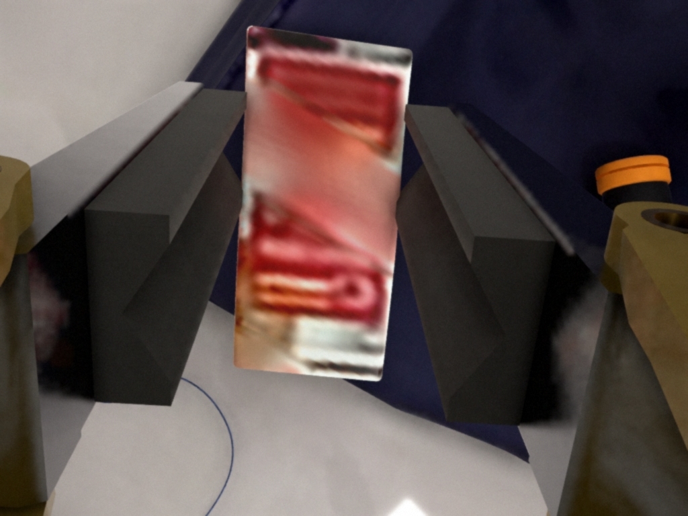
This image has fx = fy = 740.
Camera distance of the spot at pixel (410, 33)?
168 mm

Camera distance of the red packet at (304, 265)?
134 mm

Camera distance of the spot at pixel (291, 158)?
133 mm

Camera distance of the spot at pixel (389, 377)?
190 mm

Camera distance of the spot at pixel (126, 285)?
69 mm

Camera distance of the spot at pixel (324, 506)?
205 mm

